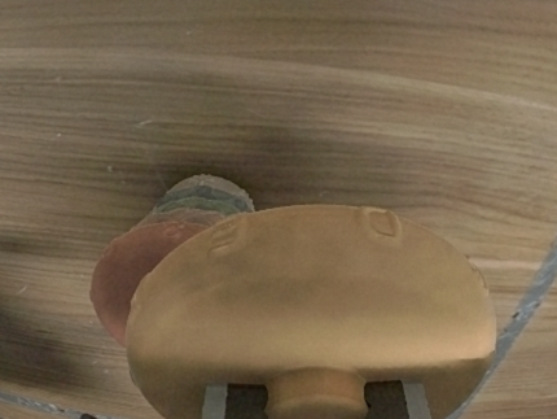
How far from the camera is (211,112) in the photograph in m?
0.215

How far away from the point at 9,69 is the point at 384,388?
0.731 feet

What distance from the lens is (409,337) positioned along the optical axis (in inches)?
3.59

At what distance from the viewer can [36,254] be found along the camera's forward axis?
274 mm

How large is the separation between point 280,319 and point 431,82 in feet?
0.523

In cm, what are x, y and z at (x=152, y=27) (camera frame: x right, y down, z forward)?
(-5.8, -8.2, 19.1)

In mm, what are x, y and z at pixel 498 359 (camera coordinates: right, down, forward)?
(180, 125, 334)

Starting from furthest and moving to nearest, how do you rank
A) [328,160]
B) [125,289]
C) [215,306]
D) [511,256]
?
[511,256], [328,160], [125,289], [215,306]

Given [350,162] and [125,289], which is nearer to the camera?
[125,289]

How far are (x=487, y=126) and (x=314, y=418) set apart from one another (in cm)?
18.1

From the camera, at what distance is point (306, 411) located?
3.60 inches

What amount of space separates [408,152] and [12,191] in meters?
0.229

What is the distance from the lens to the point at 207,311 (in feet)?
0.286

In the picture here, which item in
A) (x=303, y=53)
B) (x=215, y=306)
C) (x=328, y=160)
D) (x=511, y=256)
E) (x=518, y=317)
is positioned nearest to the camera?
(x=215, y=306)

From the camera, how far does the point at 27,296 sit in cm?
29.8

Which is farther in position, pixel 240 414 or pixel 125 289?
pixel 125 289

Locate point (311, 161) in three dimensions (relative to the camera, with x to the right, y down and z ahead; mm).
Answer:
(17, -24, 230)

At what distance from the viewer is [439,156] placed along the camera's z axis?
22.7 centimetres

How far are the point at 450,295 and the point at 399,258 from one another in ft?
0.048

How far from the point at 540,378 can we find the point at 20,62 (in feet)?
1.529

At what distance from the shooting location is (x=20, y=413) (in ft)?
1.364

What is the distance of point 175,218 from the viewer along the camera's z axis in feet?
0.593

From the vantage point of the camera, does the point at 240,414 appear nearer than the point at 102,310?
Yes
